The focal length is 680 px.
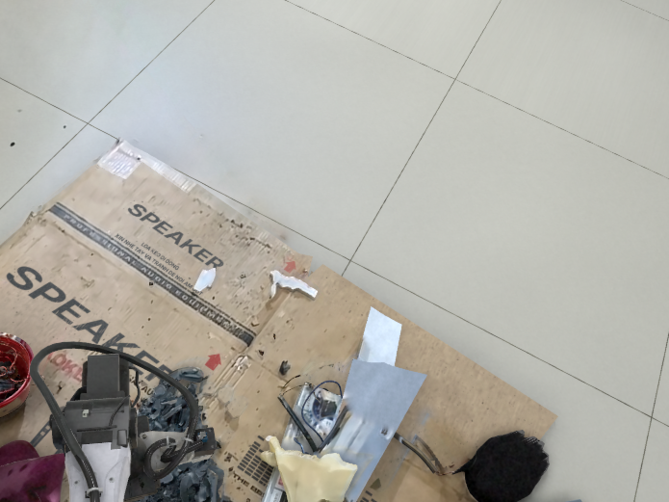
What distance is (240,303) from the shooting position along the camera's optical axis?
1.201 metres

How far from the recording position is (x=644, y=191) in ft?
5.085

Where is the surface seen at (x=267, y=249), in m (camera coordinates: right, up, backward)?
(-0.127, 0.004, -1.274)

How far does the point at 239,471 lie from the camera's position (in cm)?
104.4

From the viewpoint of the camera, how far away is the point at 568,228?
1.447 meters

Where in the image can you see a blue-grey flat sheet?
(363, 406)

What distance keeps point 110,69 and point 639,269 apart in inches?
46.88

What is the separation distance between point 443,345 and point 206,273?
17.54 inches

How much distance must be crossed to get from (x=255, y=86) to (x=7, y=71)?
524 millimetres

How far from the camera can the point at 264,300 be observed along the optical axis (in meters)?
1.214

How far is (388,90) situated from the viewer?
157.8 cm

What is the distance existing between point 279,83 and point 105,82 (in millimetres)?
378

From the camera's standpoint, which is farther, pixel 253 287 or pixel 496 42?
pixel 496 42

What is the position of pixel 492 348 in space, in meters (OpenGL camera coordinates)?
(0.286, -0.177, -1.255)

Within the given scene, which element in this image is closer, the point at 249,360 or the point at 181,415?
the point at 181,415

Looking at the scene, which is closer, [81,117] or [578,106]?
[81,117]

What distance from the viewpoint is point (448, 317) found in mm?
1273

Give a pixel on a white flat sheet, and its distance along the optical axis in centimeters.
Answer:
(376, 326), 122.5 centimeters

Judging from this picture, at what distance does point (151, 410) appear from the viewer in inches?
41.64

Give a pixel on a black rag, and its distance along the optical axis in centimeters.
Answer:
(496,471), 109.4 centimeters
